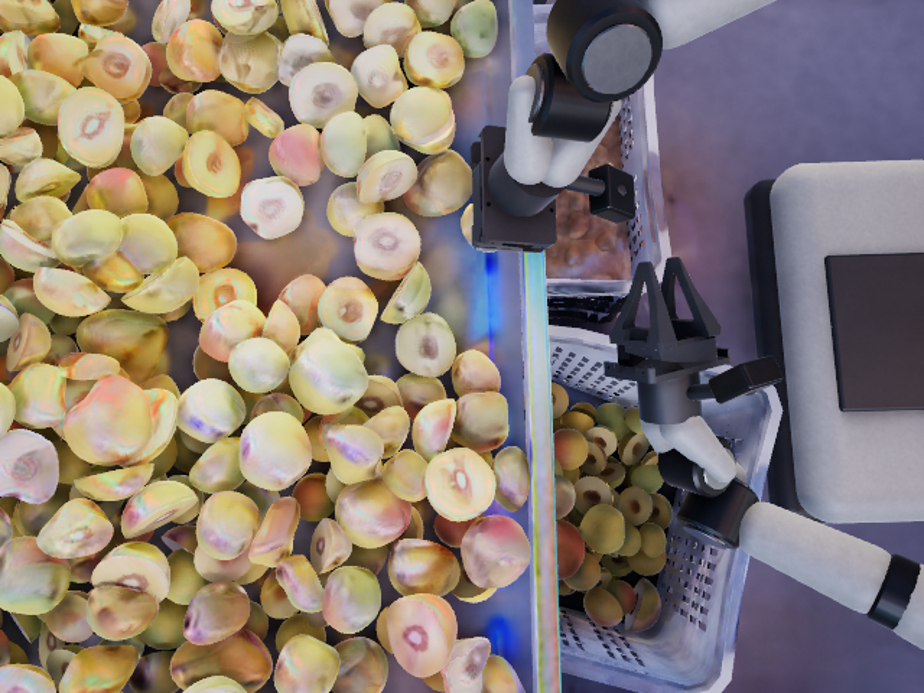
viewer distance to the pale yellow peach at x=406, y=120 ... 0.721 m
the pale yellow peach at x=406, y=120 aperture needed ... 0.058 m
